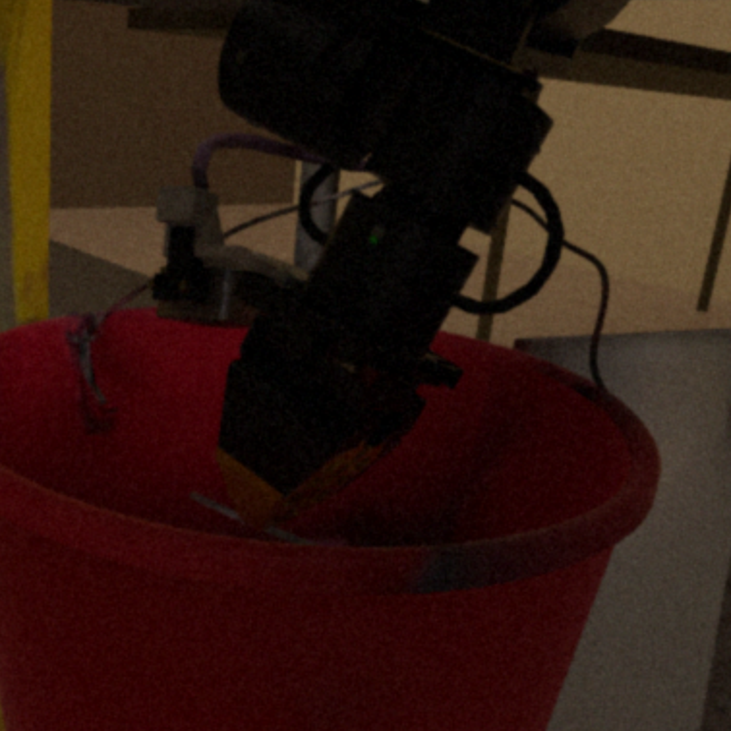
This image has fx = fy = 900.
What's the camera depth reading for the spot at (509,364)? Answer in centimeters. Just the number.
44.0
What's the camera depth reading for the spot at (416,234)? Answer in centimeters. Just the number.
33.9
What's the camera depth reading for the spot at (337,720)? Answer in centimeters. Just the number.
25.7
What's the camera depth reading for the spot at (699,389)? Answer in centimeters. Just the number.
51.3
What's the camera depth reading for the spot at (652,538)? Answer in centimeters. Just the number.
52.3
